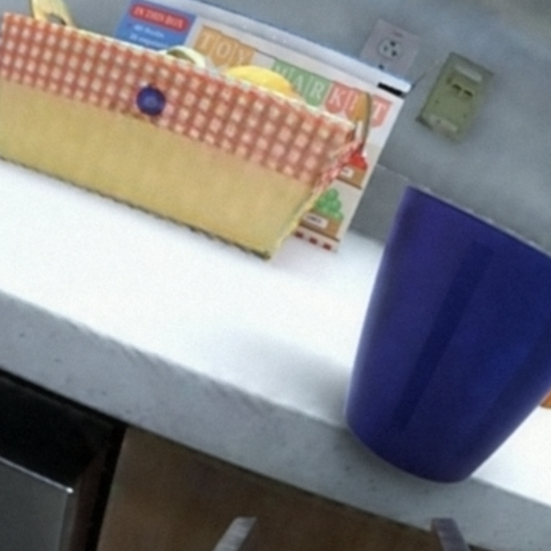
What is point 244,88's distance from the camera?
0.339 m

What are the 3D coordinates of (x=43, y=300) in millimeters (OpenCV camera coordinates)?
(-81, 6, 191)

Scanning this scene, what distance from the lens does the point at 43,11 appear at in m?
0.406

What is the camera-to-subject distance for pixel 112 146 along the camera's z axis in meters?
0.369

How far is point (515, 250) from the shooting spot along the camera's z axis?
0.138m

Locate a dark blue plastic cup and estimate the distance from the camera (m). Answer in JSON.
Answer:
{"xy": [505, 333], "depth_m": 0.144}

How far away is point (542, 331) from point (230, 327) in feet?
0.429

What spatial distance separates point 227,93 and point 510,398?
0.260 m

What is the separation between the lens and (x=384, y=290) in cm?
16.9

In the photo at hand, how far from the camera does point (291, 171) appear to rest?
13.96 inches

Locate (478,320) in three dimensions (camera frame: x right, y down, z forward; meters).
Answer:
(0.054, 0.011, 0.145)

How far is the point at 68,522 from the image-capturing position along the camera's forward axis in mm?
201

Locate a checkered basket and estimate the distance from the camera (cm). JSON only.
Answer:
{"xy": [98, 126], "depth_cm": 36.5}

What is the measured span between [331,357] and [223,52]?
36.9 centimetres

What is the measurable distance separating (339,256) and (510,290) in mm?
396

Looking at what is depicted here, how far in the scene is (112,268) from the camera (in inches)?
9.87
